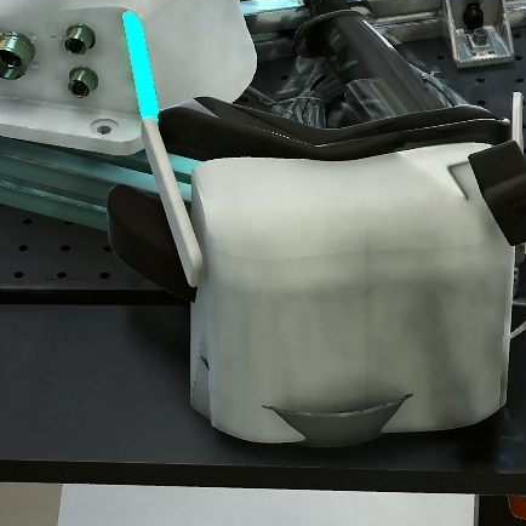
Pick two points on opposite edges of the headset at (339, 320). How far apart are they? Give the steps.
Actual size ~ 17.4 cm
Opposite edges: (338, 128), (341, 447)
Size in pixels = sqrt((341 - 338)**2 + (447 - 128)**2) = 319 px
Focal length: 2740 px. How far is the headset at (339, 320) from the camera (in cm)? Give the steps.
Depth = focal length * actual size / size in pixels = 2740 * 17.4 / 319 = 149.5 cm
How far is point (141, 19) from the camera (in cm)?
157.7
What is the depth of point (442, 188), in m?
1.444
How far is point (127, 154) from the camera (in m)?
1.609
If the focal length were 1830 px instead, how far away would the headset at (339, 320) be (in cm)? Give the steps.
Depth = focal length * actual size / size in pixels = 1830 * 17.4 / 319 = 99.8 cm
